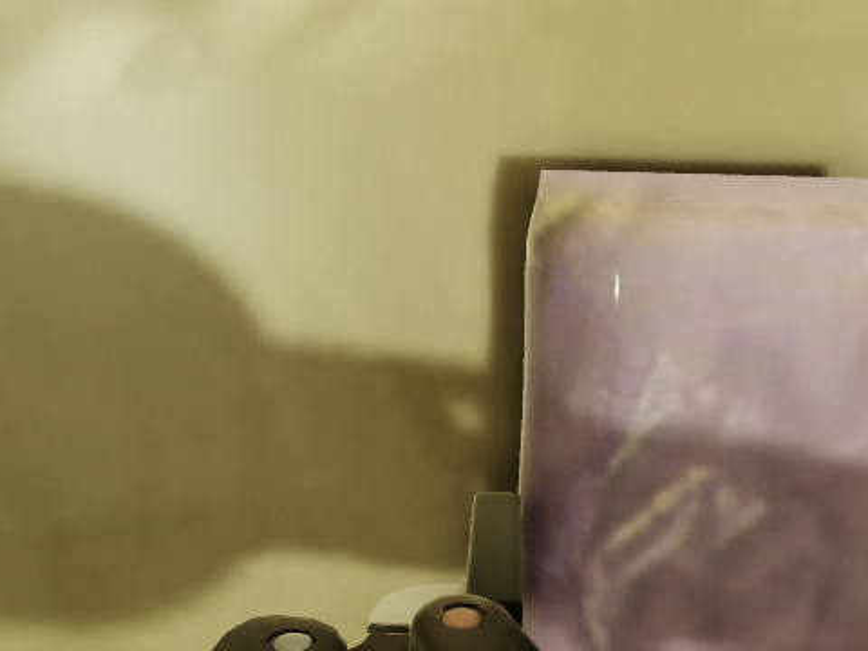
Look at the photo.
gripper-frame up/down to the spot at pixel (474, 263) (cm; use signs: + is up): 4.6
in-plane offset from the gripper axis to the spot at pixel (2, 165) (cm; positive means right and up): [-11.3, 6.1]
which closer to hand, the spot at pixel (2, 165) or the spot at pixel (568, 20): spot at pixel (568, 20)
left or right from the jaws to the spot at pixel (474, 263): left
